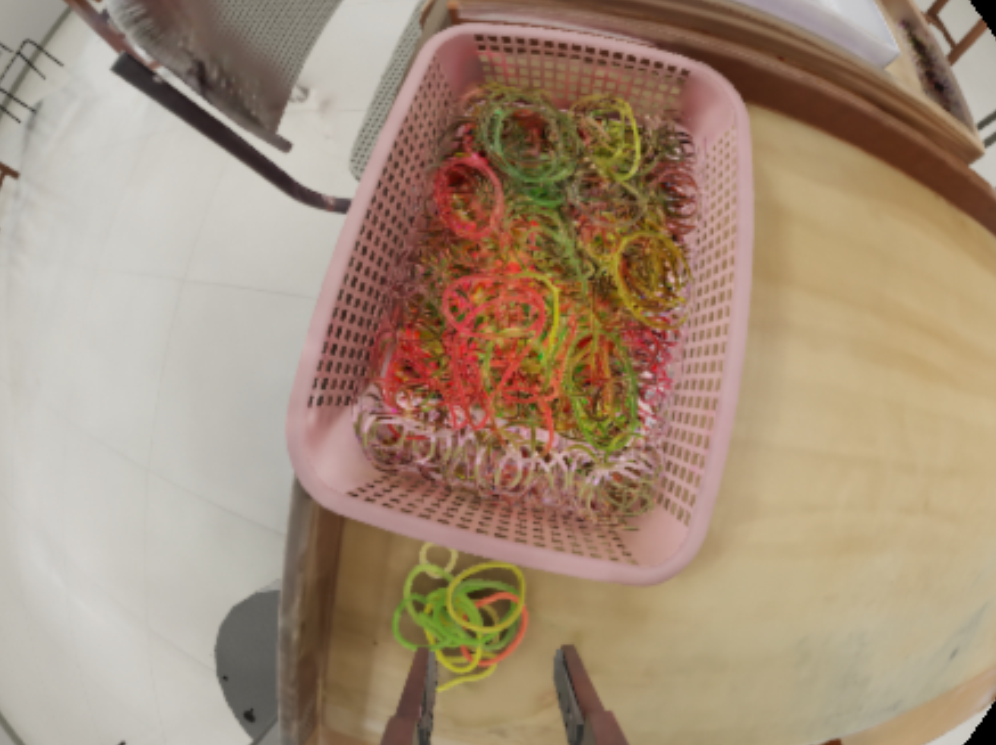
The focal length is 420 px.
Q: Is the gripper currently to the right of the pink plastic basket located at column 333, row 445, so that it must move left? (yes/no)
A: Yes.
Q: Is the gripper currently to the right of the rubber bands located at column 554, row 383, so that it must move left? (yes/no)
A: No.
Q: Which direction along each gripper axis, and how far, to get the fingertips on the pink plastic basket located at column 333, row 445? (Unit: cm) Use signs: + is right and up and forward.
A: -6.4, 7.4, 3.9
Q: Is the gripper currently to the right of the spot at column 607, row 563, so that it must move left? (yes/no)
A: No.
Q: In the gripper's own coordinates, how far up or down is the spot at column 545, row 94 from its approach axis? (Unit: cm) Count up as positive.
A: 24.9
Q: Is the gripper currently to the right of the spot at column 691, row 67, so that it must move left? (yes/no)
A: No.
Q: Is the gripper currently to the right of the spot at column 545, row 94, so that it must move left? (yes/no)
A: No.
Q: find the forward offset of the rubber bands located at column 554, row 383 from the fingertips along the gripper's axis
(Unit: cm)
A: 4.9
